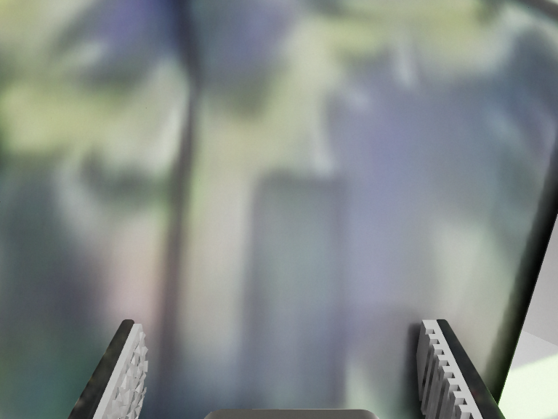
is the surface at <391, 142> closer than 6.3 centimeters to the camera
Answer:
no
